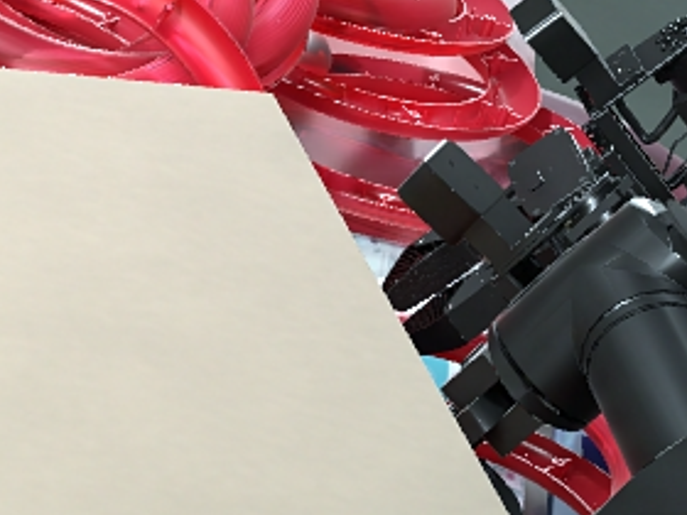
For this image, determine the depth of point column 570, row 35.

Around 3.16 m.

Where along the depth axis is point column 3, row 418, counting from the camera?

It's about 2.07 m away.

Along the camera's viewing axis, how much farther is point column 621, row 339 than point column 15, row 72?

About 0.37 m.

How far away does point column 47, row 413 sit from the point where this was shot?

I'd say 2.08 m.

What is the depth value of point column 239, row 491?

Roughly 2.06 m from the viewpoint.

